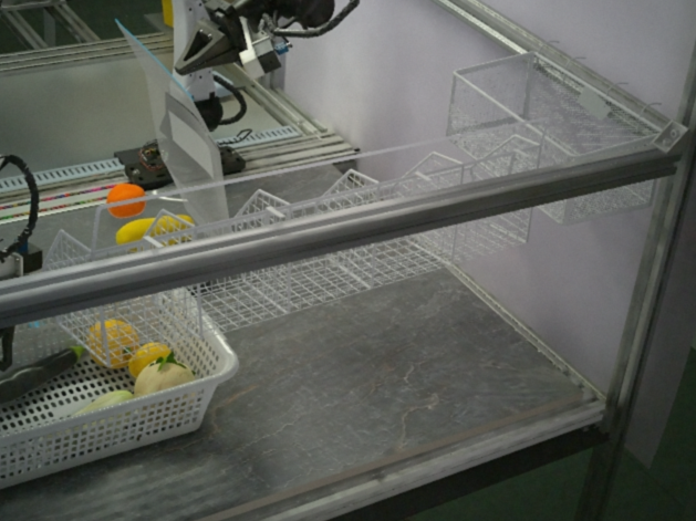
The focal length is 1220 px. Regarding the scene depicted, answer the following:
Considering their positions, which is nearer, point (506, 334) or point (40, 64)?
point (506, 334)

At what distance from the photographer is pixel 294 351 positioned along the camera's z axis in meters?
1.69

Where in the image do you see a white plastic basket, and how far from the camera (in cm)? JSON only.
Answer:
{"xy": [225, 364], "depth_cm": 148.5}

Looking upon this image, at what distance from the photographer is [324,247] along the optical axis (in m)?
1.22

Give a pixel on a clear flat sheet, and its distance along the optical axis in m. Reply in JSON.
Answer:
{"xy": [191, 157], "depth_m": 1.832}

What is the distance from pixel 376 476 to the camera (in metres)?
1.52

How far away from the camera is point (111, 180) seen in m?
2.02

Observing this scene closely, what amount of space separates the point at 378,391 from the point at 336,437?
0.378 ft

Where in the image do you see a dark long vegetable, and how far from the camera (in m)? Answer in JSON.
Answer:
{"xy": [28, 375], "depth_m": 1.531}

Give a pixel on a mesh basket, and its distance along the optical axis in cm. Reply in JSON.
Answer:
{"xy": [587, 97], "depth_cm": 159.0}

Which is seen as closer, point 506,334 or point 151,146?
point 506,334

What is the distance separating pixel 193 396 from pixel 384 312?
0.41 metres

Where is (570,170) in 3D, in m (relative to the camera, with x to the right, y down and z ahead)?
(0.253, -0.102, 1.390)

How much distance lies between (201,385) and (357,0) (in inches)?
21.05

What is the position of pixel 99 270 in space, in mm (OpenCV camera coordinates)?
(-227, 9, 1115)

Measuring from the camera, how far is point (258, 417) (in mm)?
1561

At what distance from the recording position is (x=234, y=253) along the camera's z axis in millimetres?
1160

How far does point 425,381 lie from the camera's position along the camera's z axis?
1658 mm

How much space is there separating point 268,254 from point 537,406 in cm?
58.3

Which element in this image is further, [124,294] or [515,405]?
[515,405]

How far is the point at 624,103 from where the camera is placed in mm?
1539
